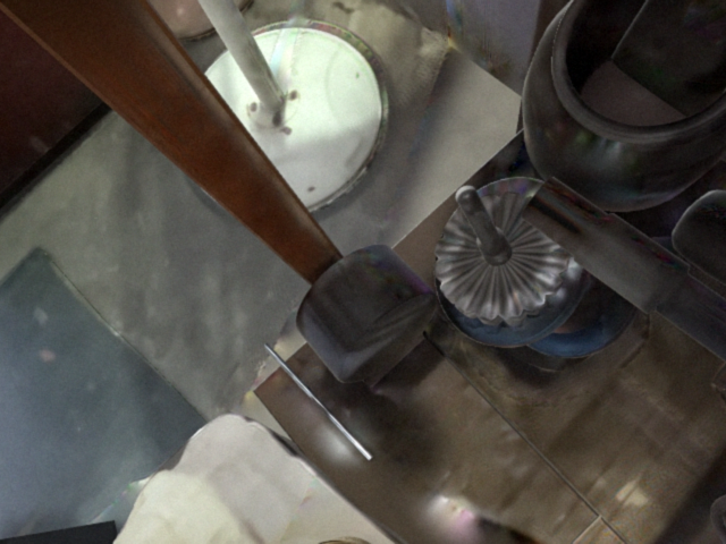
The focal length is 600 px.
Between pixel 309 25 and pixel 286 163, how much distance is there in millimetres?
321

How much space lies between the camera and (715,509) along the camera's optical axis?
45.3 centimetres

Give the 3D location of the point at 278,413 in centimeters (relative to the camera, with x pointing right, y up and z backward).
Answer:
(-10.0, -16.8, -71.3)

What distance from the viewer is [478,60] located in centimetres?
106.3

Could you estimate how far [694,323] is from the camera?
35.0 cm

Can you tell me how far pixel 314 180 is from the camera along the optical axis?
104.0cm

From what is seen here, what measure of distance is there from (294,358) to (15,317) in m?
0.685

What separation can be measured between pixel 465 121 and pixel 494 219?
557 mm

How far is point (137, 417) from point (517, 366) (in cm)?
66.5

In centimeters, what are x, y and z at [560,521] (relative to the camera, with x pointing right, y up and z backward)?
(20.8, -26.3, -63.1)

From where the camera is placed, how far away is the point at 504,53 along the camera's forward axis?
0.983 meters

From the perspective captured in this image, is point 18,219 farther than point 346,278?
Yes

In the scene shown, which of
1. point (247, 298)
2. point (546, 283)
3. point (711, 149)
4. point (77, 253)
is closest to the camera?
point (546, 283)

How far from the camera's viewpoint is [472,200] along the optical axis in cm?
46.1

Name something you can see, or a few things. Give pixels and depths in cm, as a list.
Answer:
- steel rod (339, 425): 69.0 cm
- dark grey bar (650, 269): 35.4 cm
- dark grey rounded block (362, 307): 56.2 cm
- silver-grey fluted disc (505, 253): 51.4 cm

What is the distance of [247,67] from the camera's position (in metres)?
0.941

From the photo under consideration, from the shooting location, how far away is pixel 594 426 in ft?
2.142

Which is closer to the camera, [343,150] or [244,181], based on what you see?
[244,181]
